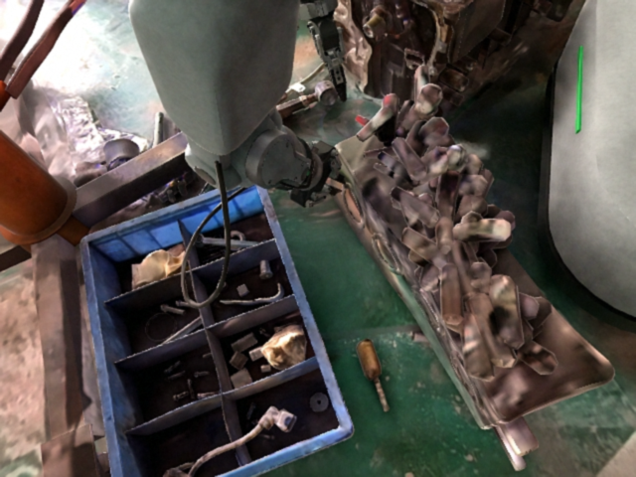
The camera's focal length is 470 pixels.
depth at the amber screwdriver near (372, 366) (inches)	28.1
front-most of the grey metal crane leg near (124, 192), the surface at (127, 464)	surface at (127, 464)
more distant of the pale grey connector near (284, 420) / the surface at (469, 22)	surface at (469, 22)
distance from the surface at (119, 299) to the crumpled beige paper near (287, 349) (inches)	11.4
the surface at (440, 361) range from camera (inches)	28.9
more distant: the crumpled beige paper near (287, 349) or the surface at (168, 244)	surface at (168, 244)
more distant of the surface at (95, 344) / the surface at (148, 168)	surface at (148, 168)
